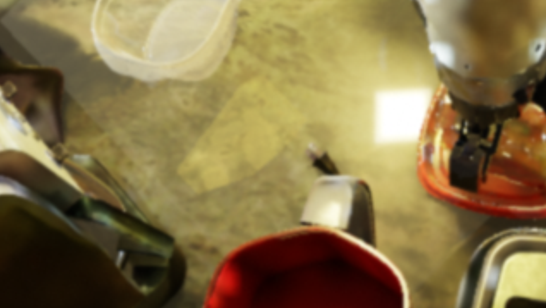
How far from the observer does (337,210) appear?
573 millimetres

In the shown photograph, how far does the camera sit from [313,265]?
2.074ft

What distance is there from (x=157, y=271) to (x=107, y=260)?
110 mm

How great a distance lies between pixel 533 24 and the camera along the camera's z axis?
0.542 metres

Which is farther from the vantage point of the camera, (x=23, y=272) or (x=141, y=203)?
(x=141, y=203)

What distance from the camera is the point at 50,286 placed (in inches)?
26.13

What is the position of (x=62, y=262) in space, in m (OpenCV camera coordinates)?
(-0.175, 0.090, 0.652)

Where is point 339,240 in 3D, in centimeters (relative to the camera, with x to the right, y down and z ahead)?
(4.7, 6.2, 57.6)

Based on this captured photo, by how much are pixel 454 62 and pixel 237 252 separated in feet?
0.688

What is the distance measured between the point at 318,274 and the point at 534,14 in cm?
24.4

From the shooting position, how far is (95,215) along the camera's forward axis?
67.2 centimetres

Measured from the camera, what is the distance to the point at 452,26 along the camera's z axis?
0.546m

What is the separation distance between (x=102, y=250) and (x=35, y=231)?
93 mm

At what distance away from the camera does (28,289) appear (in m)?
0.644

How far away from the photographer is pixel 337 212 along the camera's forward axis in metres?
0.572
